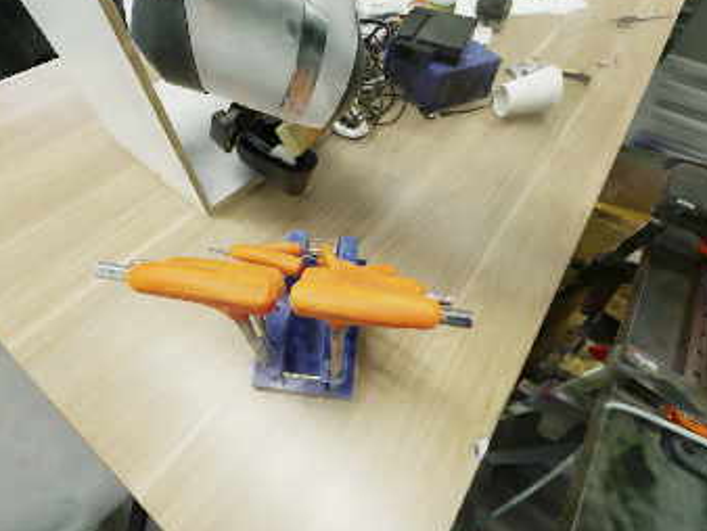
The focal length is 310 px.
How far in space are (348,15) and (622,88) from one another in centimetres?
90.2

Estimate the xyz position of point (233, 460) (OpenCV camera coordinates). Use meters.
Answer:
(-0.134, 0.220, 0.328)

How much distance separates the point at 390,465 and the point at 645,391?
0.260m

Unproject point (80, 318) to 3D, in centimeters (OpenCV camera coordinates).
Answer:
(-37.4, 7.7, 41.6)

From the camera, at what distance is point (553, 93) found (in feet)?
2.247

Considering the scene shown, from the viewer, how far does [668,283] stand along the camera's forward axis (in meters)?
0.363

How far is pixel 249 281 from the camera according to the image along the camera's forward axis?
185 millimetres

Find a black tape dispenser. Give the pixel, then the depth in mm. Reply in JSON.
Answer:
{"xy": [302, 172], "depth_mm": 503}

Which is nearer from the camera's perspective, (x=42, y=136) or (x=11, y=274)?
(x=11, y=274)

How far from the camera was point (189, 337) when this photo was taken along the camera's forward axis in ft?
1.336

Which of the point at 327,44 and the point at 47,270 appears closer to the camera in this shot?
the point at 327,44

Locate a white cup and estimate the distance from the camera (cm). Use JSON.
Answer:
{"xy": [519, 90], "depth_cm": 68.0}

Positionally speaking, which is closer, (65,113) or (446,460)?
(446,460)

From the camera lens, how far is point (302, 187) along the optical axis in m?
0.538

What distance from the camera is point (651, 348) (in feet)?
1.038

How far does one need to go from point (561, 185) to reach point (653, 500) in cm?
52.3

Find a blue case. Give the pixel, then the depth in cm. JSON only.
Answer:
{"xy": [452, 84], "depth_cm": 69.8}

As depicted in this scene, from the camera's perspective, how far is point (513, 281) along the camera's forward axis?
1.579 ft

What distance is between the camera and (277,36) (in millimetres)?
241

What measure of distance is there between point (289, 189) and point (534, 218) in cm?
42.8
